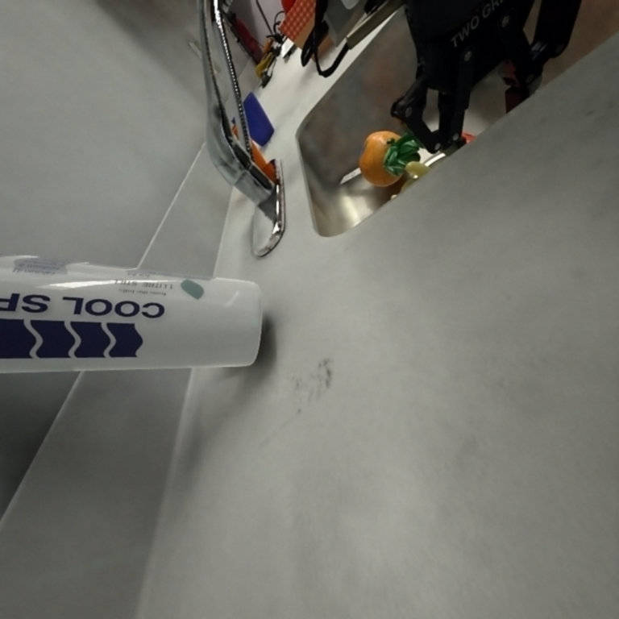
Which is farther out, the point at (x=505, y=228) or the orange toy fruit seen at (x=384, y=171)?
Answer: the orange toy fruit seen at (x=384, y=171)
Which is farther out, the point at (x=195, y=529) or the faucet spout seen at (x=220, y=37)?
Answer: the faucet spout seen at (x=220, y=37)
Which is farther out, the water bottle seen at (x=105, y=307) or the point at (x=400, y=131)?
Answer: the point at (x=400, y=131)
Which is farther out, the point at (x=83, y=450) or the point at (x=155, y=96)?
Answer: the point at (x=155, y=96)
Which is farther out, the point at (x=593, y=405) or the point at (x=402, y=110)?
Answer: the point at (x=402, y=110)
